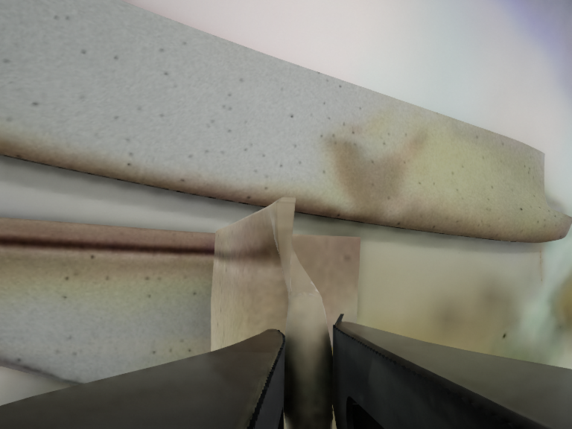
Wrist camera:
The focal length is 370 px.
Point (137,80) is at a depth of 248 millimeters.
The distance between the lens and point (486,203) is 387 millimeters.
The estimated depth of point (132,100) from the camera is 245 millimeters.
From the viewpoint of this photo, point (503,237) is 403 millimeters away.
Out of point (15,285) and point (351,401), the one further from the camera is point (15,285).
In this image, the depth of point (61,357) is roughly 240 millimeters.
